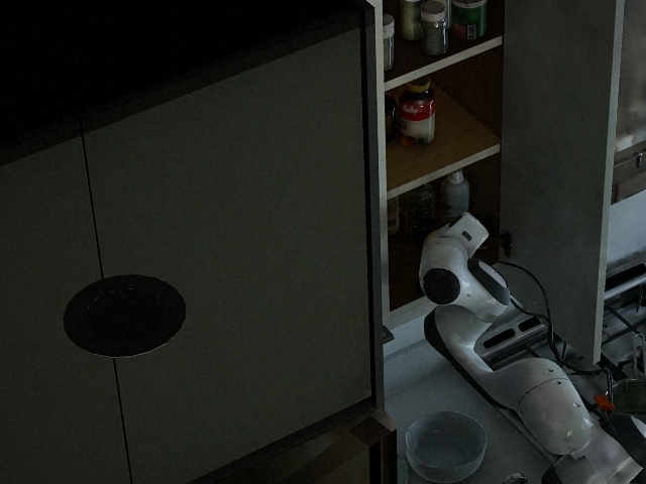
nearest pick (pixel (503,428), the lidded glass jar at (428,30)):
lidded glass jar at (428,30)
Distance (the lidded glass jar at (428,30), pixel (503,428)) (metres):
1.2
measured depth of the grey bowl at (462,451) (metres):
4.5
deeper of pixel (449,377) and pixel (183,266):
pixel (449,377)
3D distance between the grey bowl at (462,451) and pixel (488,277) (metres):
0.9
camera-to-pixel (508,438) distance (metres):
4.6
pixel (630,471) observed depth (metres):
3.6
